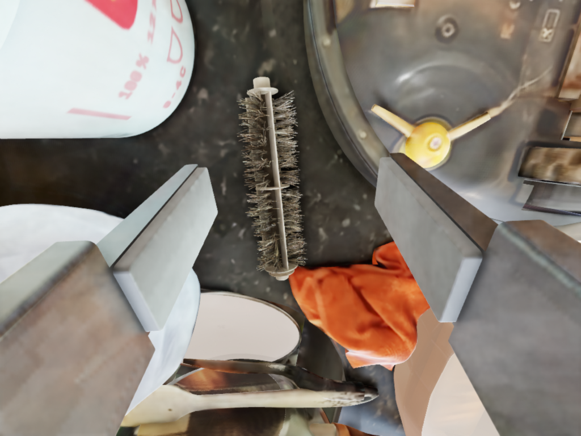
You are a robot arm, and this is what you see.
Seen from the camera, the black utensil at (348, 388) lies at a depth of 28 cm.
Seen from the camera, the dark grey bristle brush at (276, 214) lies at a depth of 23 cm.
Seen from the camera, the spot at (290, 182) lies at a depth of 22 cm.
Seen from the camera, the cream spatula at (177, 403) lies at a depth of 25 cm.
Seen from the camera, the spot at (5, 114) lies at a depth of 11 cm.
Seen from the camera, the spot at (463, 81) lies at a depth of 15 cm.
